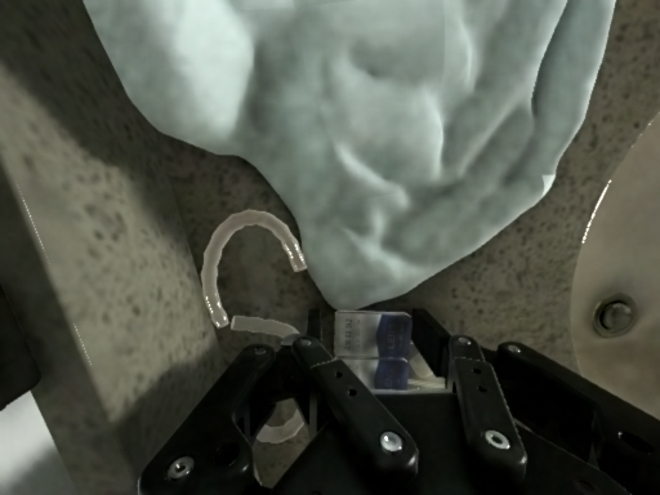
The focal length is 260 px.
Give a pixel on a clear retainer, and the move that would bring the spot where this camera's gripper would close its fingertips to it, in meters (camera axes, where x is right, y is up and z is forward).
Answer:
(281, 329), offset (-0.051, -0.004, -0.009)

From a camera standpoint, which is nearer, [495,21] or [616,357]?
[495,21]

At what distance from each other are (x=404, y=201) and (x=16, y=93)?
0.453 ft

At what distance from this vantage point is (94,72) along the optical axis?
10.2 cm

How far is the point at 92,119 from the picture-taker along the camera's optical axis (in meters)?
0.096

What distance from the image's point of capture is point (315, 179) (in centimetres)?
11.4

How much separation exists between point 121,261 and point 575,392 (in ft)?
0.538

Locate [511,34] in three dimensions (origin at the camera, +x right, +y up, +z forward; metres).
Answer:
(0.069, 0.081, 0.099)

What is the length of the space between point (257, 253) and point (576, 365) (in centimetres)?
22.9

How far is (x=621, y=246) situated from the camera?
0.327m

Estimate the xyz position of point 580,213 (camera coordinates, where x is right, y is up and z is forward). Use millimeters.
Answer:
(154, 21, 160)

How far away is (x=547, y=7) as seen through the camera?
0.094 meters

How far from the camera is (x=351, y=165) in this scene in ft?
0.346

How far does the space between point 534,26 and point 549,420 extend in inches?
5.69

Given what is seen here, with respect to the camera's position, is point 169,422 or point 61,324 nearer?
point 61,324

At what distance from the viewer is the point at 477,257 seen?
0.162 m

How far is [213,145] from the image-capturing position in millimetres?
104

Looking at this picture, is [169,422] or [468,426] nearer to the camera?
[468,426]
